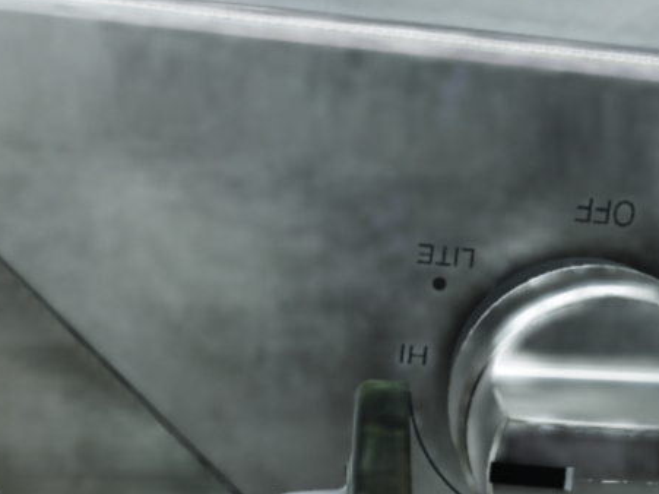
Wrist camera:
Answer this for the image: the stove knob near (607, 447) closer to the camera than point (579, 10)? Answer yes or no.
Yes.

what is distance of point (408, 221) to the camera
Approximately 7.2 in.

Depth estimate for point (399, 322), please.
Approximately 7.3 in.

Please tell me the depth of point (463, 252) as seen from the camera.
Approximately 7.2 in.

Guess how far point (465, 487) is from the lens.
Approximately 7.6 in.

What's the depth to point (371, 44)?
Approximately 6.9 in.

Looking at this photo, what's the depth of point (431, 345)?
Approximately 7.4 in.

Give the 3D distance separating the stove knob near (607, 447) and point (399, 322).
Approximately 1.8 in.

